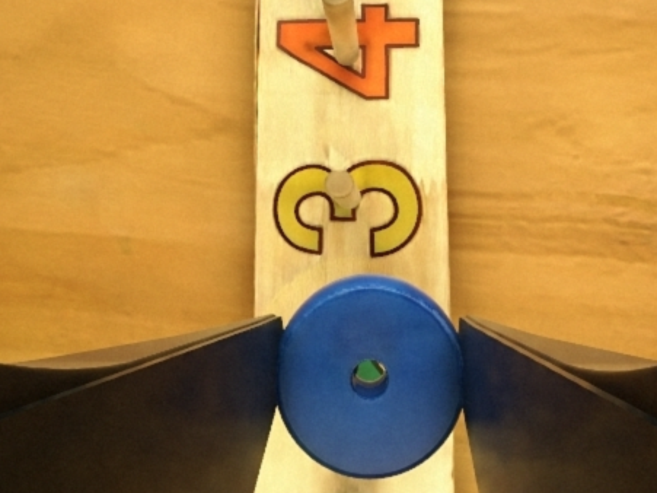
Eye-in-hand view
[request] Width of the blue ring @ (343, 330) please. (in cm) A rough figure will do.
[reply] 4 centimeters
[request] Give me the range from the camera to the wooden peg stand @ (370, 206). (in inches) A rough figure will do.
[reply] 6 inches
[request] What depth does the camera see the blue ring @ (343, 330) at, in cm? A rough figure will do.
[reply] 11 centimeters
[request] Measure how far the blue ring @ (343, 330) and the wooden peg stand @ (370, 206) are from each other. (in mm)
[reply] 51 millimeters
